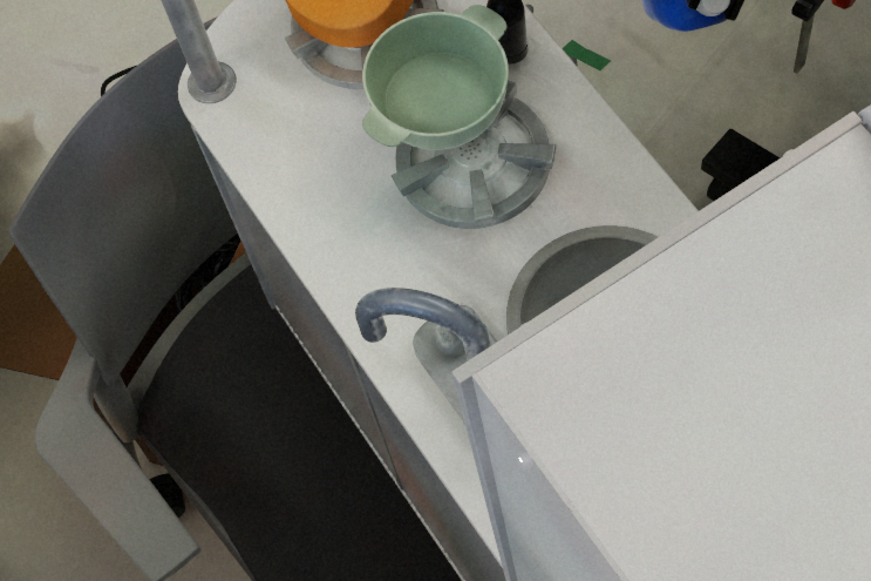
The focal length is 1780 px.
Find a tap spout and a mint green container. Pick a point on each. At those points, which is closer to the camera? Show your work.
Tap spout: at (373, 308), depth ~ 128.4 cm
Mint green container: at (440, 61), depth ~ 151.1 cm
Comparison: 128.4 < 151.1
Answer: tap spout
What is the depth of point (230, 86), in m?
1.557
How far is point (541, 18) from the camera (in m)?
2.661
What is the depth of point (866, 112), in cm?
105.6
